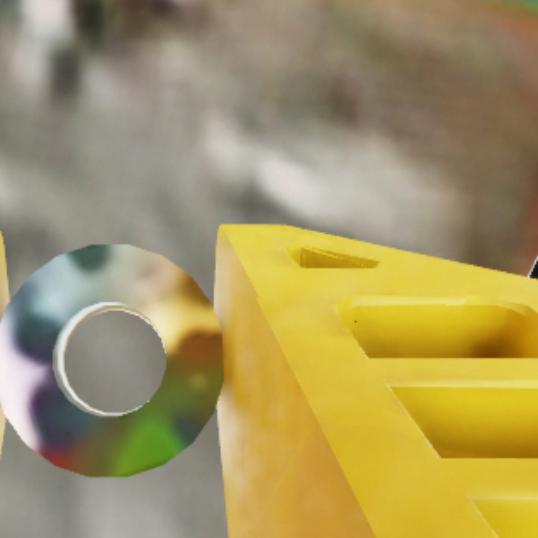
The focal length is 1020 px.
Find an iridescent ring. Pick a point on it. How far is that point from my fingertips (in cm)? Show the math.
Where the fingertips would meet: at (112, 287), depth ≈ 8.4 cm
Iridescent ring: at (63, 309), depth ≈ 7.9 cm
Ahead = object depth - fingertip depth = 7.9 - 8.4 = -0.5 cm
Right of the fingertips ≈ -0.4 cm
Down from the fingertips ≈ 0.2 cm
Total distance = √(ahead² + right² + down²) = √((-0.5)² + (-0.4)² + 0.2²) = 0.7 cm
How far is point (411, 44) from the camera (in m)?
0.112
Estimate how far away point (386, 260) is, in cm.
6.7
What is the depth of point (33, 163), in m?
0.110
